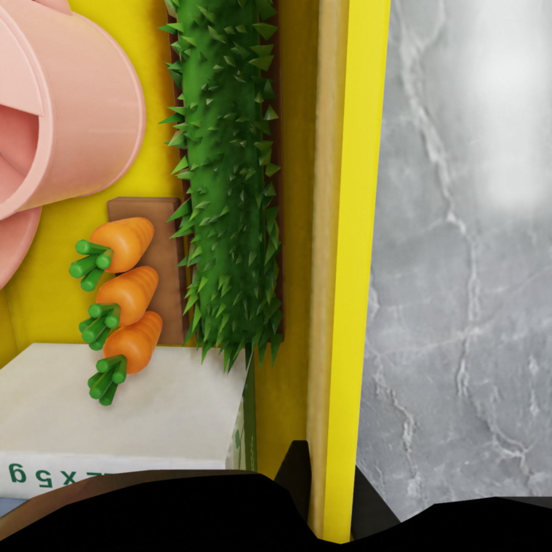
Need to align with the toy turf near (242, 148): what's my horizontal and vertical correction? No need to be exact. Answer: 2 cm to the left / 8 cm up.
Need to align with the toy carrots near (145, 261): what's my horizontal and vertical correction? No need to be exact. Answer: 5 cm to the left / 4 cm up.
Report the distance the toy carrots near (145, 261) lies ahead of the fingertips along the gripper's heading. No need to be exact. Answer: 4 cm.
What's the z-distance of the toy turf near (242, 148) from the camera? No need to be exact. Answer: 12 cm.
